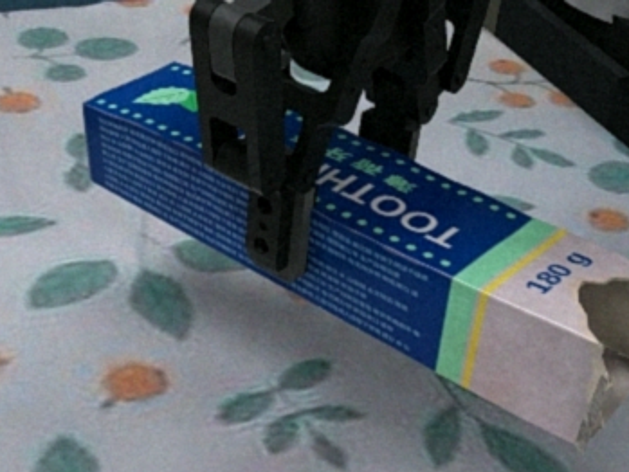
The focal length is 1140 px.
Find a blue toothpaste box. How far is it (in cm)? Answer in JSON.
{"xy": [469, 317], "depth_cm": 35.6}
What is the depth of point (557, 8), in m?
0.743
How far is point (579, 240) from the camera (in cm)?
37.3
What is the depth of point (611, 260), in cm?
36.5
